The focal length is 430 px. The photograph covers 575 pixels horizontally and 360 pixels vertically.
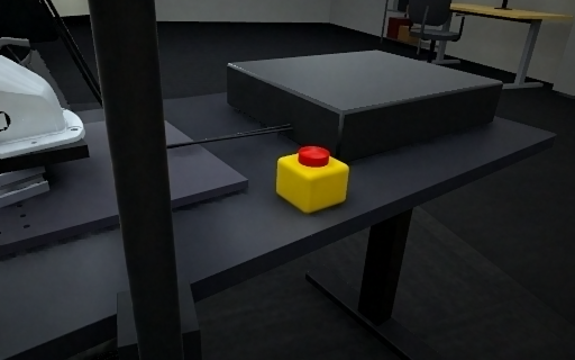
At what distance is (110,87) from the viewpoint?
0.725 feet

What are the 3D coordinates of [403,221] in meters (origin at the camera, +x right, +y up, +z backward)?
(0.310, -0.109, -1.139)

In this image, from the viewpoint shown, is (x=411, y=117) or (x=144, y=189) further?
(x=411, y=117)

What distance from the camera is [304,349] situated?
1.268 meters

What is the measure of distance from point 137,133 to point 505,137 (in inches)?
31.38

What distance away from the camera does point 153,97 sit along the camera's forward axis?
0.230 m

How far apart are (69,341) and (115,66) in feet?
0.826

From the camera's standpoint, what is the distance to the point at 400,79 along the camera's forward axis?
841mm

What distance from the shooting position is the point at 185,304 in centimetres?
35.1

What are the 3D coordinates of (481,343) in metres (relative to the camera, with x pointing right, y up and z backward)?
(0.599, -0.505, -1.321)

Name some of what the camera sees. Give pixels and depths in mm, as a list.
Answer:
- dark grey box (311, 90): 730 mm
- emergency stop box (310, 178): 512 mm

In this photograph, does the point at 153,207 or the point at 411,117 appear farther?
the point at 411,117

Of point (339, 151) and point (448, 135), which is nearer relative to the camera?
point (339, 151)

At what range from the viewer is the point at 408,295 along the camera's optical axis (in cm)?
150.6

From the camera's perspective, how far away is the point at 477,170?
0.706 metres

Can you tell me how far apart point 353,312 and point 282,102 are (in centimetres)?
82.6

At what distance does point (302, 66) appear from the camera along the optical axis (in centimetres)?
89.2

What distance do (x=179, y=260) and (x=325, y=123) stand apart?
1.093 ft
